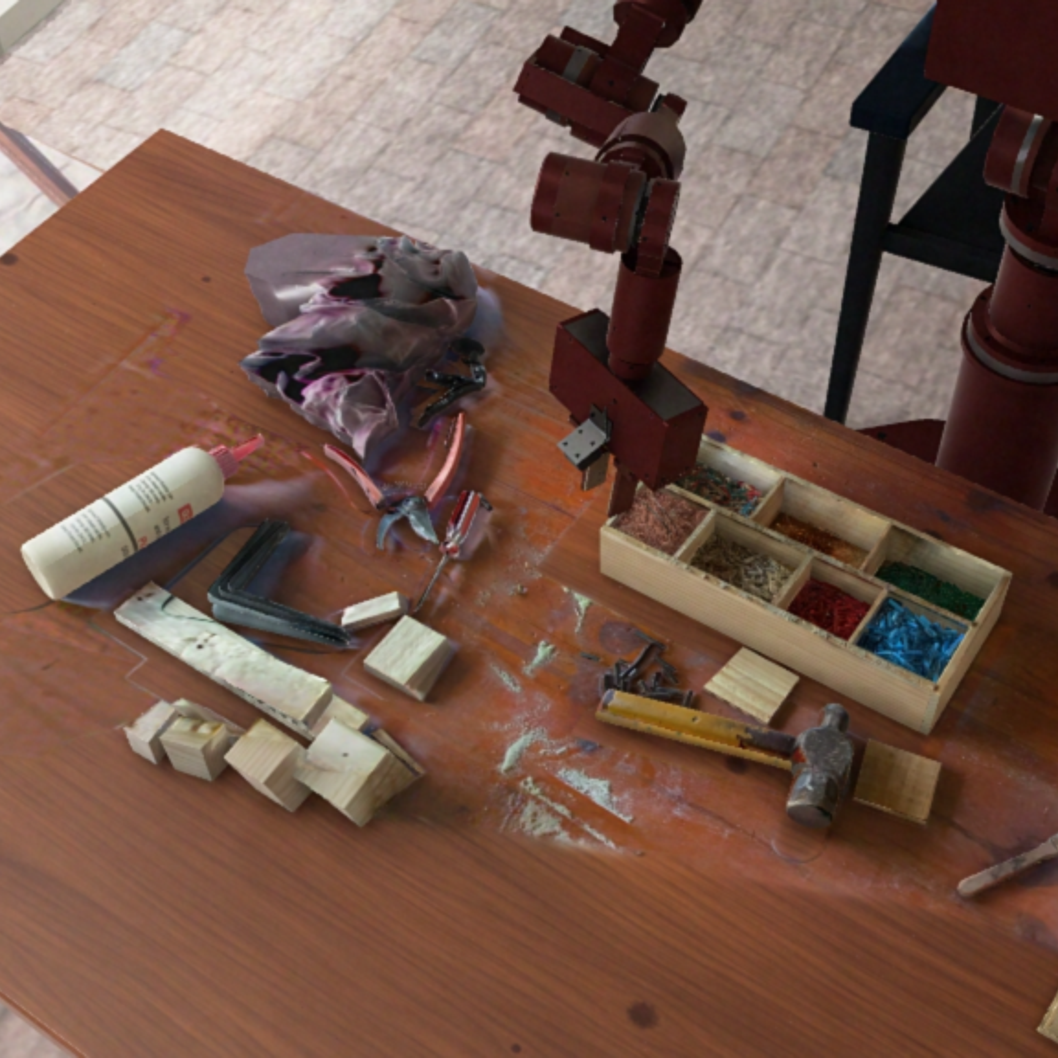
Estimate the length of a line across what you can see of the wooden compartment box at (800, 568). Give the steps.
Real span: about 15.5 cm
Edges: (760, 651), (837, 496)
Span in the image = sqrt((837 - 760)^2 + (651 - 496)^2) = 173 px
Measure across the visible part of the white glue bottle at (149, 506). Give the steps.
Real span: about 19.1 cm
Edges: (33, 576), (218, 466)
Span in the image = sqrt((218 - 33)^2 + (576 - 466)^2) = 215 px
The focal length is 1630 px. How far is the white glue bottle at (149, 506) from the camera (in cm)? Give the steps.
Depth = focal length * real span / span in the image = 1630 * 19.1 / 215 = 144.8 cm
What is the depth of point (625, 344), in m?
1.255
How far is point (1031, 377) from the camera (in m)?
1.667
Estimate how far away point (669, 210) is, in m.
1.164
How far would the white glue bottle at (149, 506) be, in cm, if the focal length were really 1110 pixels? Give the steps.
Depth = focal length * real span / span in the image = 1110 * 19.1 / 215 = 98.6 cm
